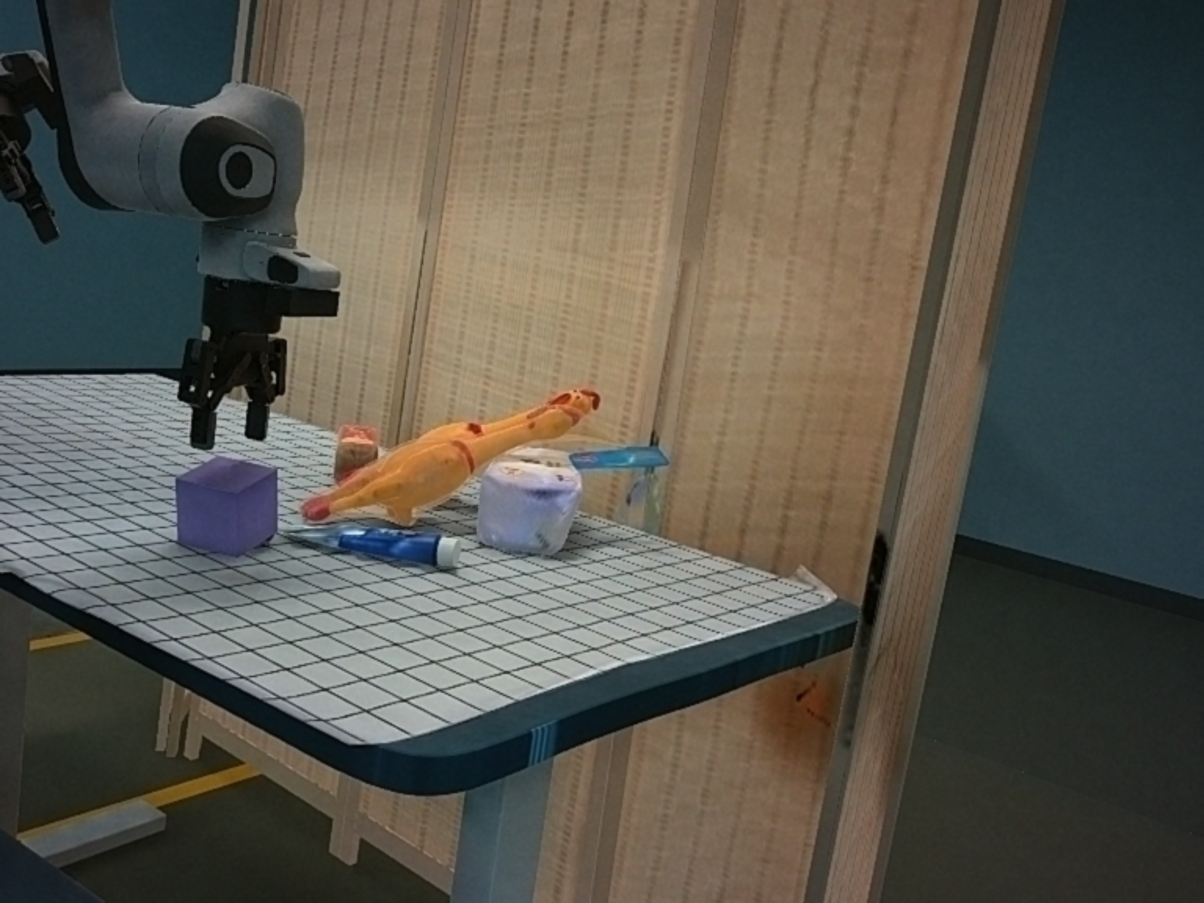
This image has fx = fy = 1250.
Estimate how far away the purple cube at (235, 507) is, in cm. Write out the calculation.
Actual size ≈ 9.8 cm
Endpoints: (175, 507), (277, 507)
Size in the image = 277 − 175 = 102 px
Distance from the camera = focal length × actual size ÷ size in the image = 1250 × 9.8 ÷ 102 = 120.1 cm
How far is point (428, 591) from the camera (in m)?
1.203
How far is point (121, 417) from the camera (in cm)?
177.9
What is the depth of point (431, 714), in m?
0.919
